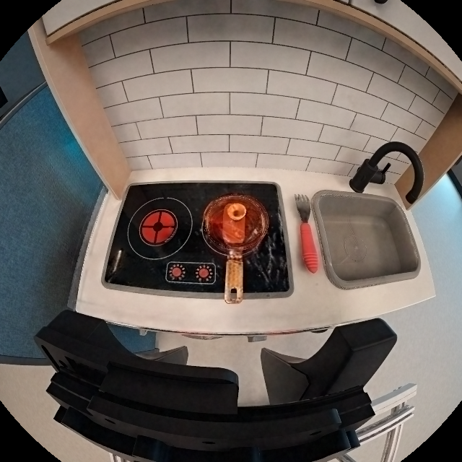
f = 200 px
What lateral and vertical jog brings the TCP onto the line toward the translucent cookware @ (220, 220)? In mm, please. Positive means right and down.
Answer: -8, -75
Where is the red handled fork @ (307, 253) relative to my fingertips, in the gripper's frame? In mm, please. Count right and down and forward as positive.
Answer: 113, -30, 136
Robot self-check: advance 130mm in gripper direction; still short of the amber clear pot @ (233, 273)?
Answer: No.
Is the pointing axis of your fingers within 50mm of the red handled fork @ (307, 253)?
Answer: No.
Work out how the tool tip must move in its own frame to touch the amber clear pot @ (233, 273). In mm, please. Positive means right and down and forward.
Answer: 8, -19, 101
